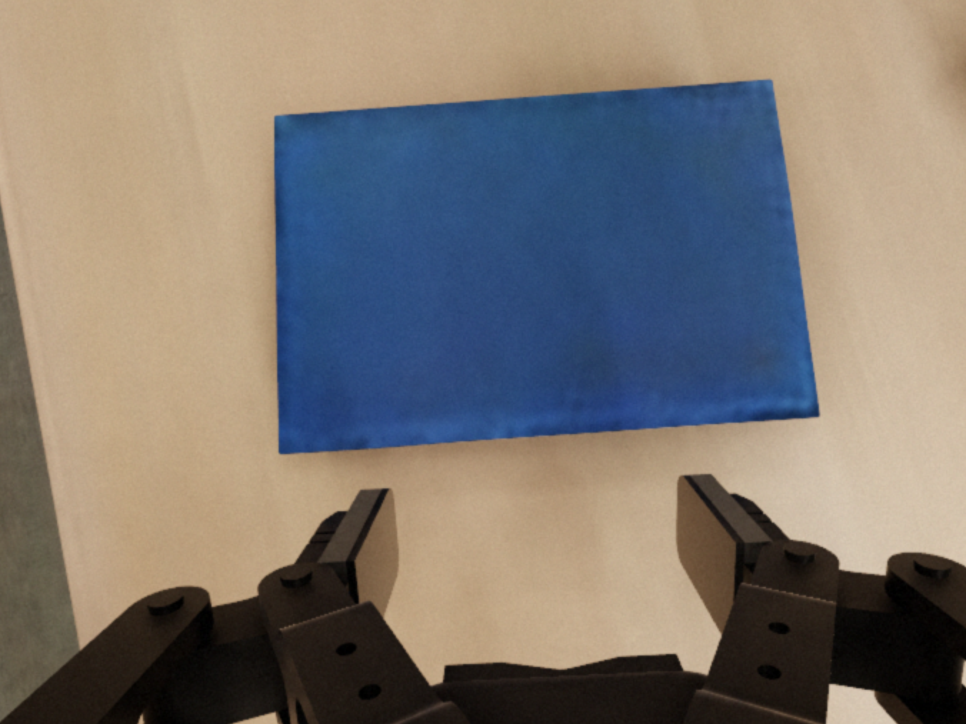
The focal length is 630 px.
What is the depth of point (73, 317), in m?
0.237
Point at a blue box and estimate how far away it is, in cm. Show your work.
Location: (638, 212)
Endpoints: (276, 286), (797, 248)
Apparent span = sqrt((797 - 276)^2 + (286 - 248)^2) = 522 px
Real span: about 15.6 cm
Depth = focal length * real span / apparent span = 630 * 15.6 / 522 = 18.8 cm
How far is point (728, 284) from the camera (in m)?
0.186
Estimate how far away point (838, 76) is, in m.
0.235
